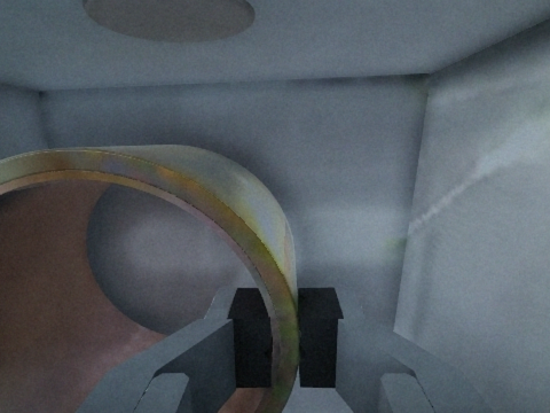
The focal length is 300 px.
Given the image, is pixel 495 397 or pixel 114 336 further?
pixel 114 336

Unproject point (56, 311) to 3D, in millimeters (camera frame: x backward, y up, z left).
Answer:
(-104, -35, 73)

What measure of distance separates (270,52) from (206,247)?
0.081 meters

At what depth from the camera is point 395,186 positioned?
11.9 cm

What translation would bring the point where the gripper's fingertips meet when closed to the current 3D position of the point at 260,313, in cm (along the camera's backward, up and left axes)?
(1.8, 0.5, 0.6)

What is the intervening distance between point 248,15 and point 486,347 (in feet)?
0.298

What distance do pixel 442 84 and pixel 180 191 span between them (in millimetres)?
94

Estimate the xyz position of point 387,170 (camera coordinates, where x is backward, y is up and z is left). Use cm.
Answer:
(-11.7, 1.4, -4.5)

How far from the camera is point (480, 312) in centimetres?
7.5

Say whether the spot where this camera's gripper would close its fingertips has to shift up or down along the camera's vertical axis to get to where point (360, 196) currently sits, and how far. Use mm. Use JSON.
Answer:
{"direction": "up", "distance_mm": 33}

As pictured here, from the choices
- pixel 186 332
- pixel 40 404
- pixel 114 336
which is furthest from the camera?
pixel 114 336

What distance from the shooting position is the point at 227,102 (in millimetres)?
115

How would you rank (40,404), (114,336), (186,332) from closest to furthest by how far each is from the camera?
(186,332) → (40,404) → (114,336)

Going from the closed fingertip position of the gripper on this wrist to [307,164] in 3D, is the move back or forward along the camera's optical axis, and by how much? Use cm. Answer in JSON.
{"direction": "forward", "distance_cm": 3.3}

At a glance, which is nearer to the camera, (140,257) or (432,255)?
(432,255)

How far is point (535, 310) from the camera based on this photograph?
0.191ft

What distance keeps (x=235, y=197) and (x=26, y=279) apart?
0.075 meters

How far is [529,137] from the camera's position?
2.44 inches

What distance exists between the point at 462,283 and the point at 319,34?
7.6 centimetres

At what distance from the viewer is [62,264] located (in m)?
0.109

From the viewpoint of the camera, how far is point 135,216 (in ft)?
0.415

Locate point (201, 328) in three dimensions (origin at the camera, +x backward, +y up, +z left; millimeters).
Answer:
(-62, -25, 15)

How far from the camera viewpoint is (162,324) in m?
0.137

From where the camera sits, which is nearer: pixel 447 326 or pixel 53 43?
pixel 53 43

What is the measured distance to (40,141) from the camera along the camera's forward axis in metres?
0.118

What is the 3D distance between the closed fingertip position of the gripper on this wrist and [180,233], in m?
0.062

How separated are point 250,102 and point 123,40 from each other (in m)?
0.054
